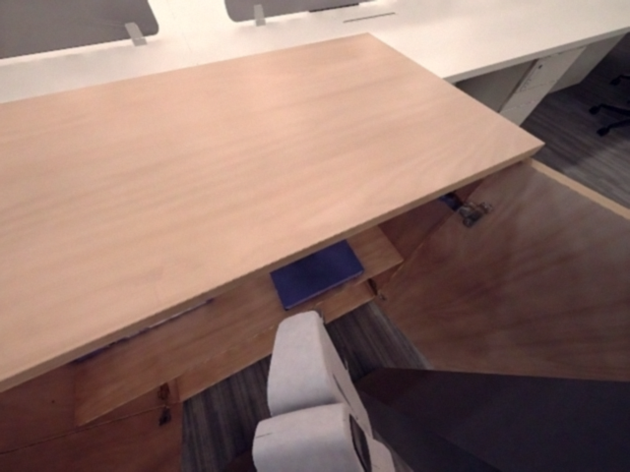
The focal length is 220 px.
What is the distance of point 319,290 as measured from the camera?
1.818 feet

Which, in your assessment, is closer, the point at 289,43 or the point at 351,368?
the point at 289,43

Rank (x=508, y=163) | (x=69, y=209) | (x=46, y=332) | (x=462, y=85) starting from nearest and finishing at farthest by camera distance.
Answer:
(x=46, y=332), (x=69, y=209), (x=508, y=163), (x=462, y=85)

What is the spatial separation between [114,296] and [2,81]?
1035 millimetres

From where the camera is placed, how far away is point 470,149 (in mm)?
274

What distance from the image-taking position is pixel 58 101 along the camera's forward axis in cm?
32.1

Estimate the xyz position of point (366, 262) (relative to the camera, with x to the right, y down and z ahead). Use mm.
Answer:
(152, 77, 637)

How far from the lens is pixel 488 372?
607 mm

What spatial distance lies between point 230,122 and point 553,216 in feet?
1.537

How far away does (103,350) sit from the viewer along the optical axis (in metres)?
0.515

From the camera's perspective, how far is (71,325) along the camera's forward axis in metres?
0.166

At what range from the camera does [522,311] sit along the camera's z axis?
421mm

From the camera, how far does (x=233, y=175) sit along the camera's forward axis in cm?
24.8

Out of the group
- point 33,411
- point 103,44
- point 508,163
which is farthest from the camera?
point 103,44

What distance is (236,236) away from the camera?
20.7 centimetres

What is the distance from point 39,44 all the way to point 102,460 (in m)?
1.199

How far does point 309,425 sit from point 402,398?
1.390ft

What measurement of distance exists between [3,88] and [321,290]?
108.1cm

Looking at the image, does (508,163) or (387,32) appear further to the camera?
(387,32)

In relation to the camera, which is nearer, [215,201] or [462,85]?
[215,201]

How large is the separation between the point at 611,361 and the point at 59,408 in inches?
39.33

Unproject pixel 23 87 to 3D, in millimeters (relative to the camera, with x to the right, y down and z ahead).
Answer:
(-849, -434, 629)

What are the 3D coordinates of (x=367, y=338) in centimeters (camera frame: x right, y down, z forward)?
(23.7, 46.2, 97.2)
